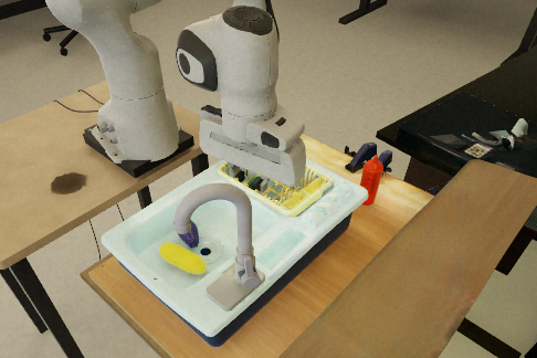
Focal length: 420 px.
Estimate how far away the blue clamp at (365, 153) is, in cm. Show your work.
Real span: about 7.8 cm
Endpoints: (349, 170), (375, 143)
Apparent span = sqrt((375 - 349)^2 + (170 - 143)^2) = 37 px
Depth = focal length * real span / apparent span = 420 * 7.8 / 37 = 88.5 cm
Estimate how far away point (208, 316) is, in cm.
56.6
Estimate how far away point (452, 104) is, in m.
1.191
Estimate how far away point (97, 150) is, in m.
0.989
